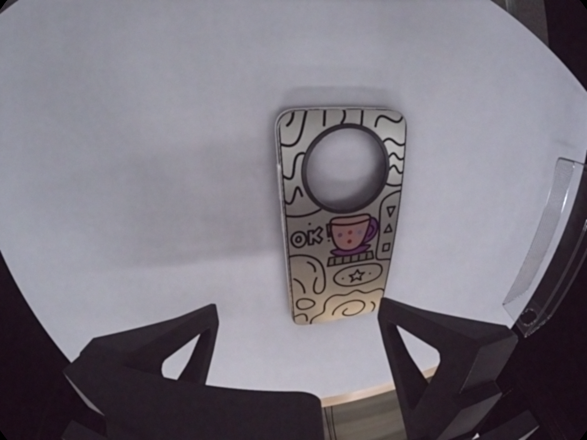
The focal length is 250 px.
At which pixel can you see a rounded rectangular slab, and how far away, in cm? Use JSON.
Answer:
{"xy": [351, 272], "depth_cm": 17.6}

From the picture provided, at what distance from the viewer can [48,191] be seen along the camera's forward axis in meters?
0.12

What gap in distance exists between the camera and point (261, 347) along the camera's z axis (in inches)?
8.59

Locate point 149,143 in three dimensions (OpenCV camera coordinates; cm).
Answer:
(-8.5, -4.5, 12.5)

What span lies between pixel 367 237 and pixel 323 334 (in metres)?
0.12

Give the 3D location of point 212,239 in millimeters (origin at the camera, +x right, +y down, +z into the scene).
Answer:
(-54, 13, 159)

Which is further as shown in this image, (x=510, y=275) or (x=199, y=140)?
(x=510, y=275)

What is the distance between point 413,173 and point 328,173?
6.4 centimetres

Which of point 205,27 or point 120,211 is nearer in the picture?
point 205,27

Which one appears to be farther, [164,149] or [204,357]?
[164,149]

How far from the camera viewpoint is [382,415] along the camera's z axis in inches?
42.44

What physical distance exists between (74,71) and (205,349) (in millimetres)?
183

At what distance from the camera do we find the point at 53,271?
0.486 ft

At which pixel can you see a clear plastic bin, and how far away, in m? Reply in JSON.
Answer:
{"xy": [562, 244], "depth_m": 0.180}

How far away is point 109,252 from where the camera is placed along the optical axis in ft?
0.49

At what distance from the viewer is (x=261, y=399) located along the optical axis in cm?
4.4

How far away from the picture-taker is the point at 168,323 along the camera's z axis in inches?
3.26

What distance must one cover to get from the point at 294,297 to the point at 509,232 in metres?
0.26

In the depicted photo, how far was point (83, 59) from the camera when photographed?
9.1 cm
